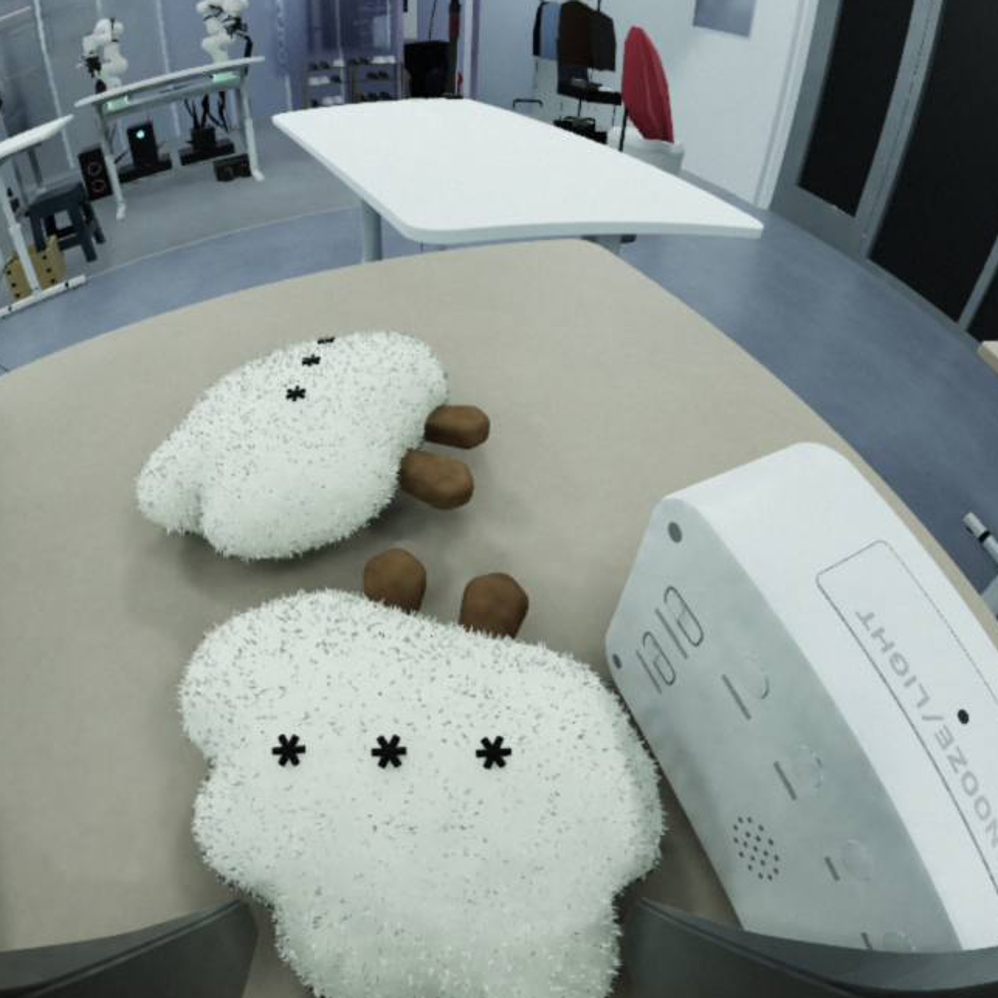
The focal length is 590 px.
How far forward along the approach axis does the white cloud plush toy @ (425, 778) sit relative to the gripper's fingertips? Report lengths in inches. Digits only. 0.2
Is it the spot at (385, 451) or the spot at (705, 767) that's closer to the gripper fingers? spot at (705, 767)
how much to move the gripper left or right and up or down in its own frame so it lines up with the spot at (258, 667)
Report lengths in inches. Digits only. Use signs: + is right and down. [-1.3, -1.7]
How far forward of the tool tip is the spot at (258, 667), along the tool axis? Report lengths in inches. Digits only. 1.0
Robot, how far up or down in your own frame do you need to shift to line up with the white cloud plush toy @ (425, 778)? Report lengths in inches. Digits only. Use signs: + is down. -1.4
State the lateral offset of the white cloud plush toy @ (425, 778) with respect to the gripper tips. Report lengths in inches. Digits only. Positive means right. -0.1
